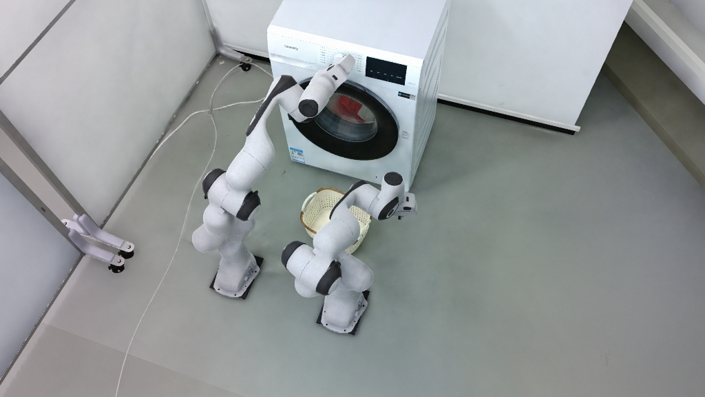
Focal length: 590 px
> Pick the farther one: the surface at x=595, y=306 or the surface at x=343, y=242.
The surface at x=595, y=306.
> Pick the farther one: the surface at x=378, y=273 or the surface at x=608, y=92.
The surface at x=608, y=92.
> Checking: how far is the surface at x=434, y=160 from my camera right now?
~2.89m.
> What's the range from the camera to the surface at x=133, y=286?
~2.60m.
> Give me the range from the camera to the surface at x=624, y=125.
~2.97m.
